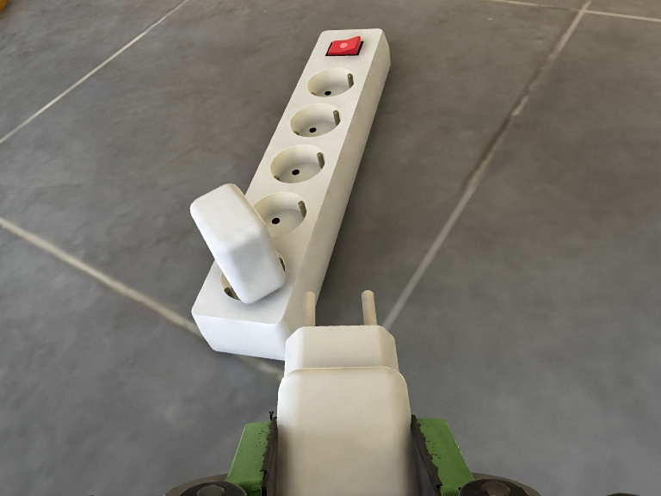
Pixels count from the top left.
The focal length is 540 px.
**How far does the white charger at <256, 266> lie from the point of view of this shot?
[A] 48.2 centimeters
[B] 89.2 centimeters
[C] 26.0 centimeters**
C

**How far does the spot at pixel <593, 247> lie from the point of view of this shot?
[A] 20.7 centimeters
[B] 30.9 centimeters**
B

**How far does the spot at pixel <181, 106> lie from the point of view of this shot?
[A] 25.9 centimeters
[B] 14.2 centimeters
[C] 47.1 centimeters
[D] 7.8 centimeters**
C

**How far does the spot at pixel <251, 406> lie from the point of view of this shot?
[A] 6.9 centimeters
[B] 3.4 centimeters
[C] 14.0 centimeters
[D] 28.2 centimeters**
D

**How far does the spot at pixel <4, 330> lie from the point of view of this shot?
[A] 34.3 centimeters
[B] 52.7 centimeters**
A

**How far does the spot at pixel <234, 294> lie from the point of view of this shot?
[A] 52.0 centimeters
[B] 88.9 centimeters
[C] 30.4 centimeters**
C

